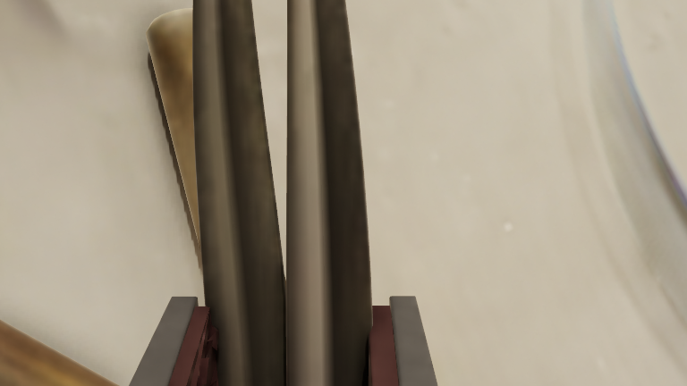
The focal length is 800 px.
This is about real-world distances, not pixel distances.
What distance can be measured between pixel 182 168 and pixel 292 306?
12.4 centimetres

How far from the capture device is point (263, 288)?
4.05 inches

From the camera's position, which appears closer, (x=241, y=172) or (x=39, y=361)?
(x=241, y=172)

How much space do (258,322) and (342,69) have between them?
0.036m

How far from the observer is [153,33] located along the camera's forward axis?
0.717 feet

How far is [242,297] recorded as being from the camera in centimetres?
10.4

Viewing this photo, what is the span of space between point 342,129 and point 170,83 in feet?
0.442

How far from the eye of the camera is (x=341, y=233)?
0.315ft

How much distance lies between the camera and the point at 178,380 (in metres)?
0.091

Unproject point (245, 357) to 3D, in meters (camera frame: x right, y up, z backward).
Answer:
(-0.013, -0.022, -0.107)

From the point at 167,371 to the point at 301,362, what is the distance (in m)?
0.019

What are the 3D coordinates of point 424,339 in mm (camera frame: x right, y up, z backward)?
(10, -18, -98)

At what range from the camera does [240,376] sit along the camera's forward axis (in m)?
0.108

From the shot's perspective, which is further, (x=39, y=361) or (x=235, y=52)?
(x=39, y=361)

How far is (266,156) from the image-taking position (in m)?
0.097

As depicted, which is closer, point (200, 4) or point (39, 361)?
point (200, 4)

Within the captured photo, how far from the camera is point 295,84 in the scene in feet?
0.300
